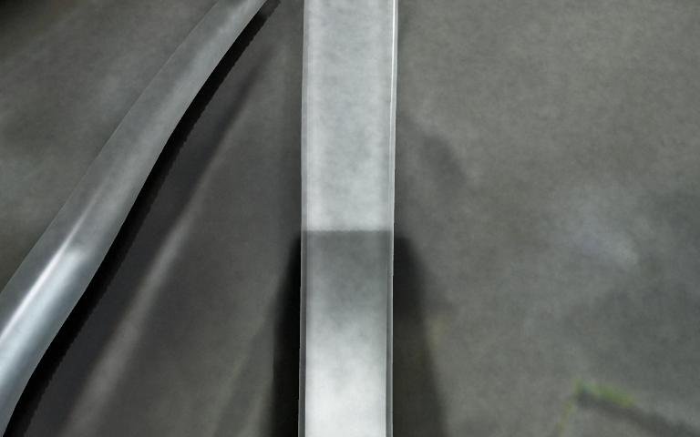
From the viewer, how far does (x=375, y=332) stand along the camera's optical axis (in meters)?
0.099

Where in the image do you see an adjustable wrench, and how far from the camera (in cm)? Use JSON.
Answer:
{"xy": [332, 137], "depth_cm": 11.3}

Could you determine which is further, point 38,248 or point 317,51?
point 317,51

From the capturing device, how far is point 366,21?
123 millimetres

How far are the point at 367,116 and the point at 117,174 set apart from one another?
60 millimetres

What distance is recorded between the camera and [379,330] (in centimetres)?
9.9

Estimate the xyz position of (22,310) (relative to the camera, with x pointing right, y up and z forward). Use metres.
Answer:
(-0.067, -0.019, 0.094)

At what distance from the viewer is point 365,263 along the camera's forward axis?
10.4 cm

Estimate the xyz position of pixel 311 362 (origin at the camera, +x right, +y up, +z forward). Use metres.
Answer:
(-0.008, -0.031, 0.097)

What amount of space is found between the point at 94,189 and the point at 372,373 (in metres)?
0.073

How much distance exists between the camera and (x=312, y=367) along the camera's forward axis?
0.318 feet

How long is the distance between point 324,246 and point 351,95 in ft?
0.130

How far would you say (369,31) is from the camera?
12.2 cm

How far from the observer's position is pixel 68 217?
0.099 m

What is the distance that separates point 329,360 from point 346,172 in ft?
0.142

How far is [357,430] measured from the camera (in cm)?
9.3

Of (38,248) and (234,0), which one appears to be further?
(234,0)

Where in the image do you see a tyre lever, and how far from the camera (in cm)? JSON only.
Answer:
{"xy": [79, 257], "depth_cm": 9.9}
